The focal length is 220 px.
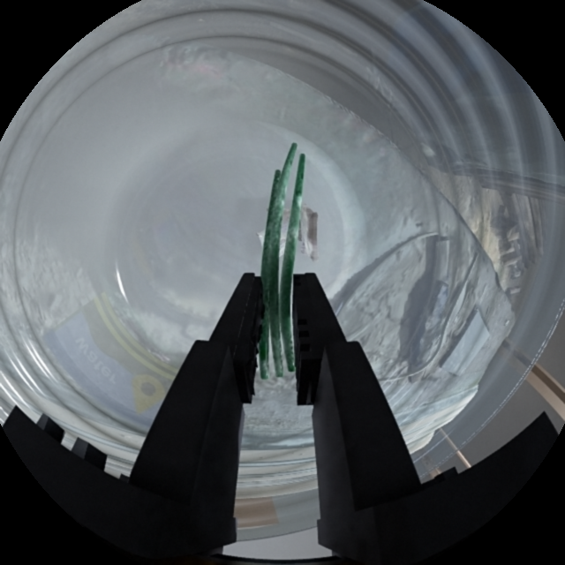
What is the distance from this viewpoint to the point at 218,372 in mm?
28

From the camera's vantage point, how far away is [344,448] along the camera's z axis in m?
0.018

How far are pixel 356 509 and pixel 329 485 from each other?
1.3cm

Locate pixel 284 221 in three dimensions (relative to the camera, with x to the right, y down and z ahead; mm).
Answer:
(1, -33, 114)

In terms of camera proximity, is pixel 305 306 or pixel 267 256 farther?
pixel 267 256

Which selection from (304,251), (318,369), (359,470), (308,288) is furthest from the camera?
(304,251)

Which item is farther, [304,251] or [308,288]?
[304,251]

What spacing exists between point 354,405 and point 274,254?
58 millimetres

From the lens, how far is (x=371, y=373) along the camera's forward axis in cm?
2.7

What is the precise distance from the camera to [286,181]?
0.075m

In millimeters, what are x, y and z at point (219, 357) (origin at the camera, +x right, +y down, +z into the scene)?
(-9, 11, 31)

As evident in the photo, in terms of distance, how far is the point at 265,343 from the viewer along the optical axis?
0.238 ft

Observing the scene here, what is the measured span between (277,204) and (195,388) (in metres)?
0.066

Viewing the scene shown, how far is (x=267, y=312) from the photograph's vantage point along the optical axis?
0.240ft

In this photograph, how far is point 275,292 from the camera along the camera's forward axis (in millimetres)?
73

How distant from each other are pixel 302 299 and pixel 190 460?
44 mm

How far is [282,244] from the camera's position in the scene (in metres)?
0.126
